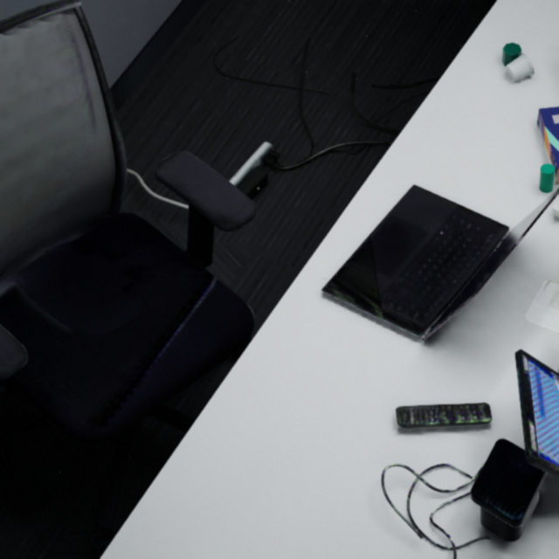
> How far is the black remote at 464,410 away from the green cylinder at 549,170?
~2.0 feet
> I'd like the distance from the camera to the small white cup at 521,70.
~15.9 feet
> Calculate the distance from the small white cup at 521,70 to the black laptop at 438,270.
~1.9 feet
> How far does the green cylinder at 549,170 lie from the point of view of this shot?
~15.1 feet
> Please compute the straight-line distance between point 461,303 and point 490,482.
~1.3 feet
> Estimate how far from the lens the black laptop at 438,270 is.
~14.8 feet
